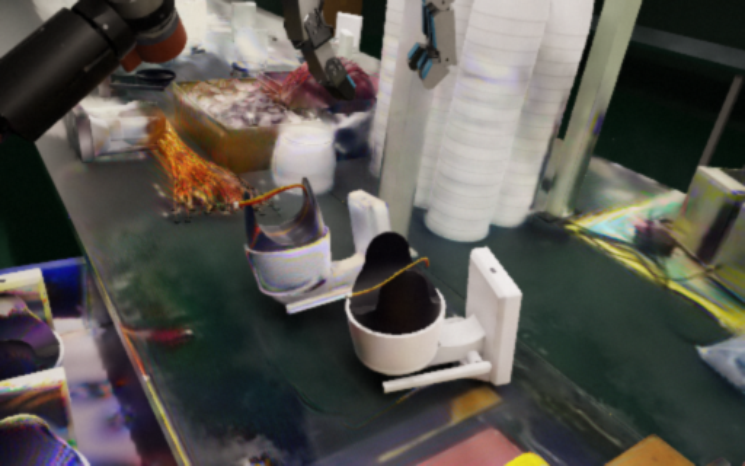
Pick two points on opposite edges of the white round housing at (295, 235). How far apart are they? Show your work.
Actual size ≈ 10.5 cm
Edges: (246, 255), (324, 224)
Apparent size = √((324 - 246)² + (255 - 224)²) = 84 px
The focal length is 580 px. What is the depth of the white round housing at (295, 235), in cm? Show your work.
Distance from the camera = focal length · actual size / apparent size = 580 · 10.5 / 84 = 72.5 cm
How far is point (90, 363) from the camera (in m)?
0.852
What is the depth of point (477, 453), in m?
0.606
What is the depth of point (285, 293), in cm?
72.8
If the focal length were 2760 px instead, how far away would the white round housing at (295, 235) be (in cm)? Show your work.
Distance from the camera = focal length · actual size / apparent size = 2760 · 10.5 / 84 = 345.0 cm
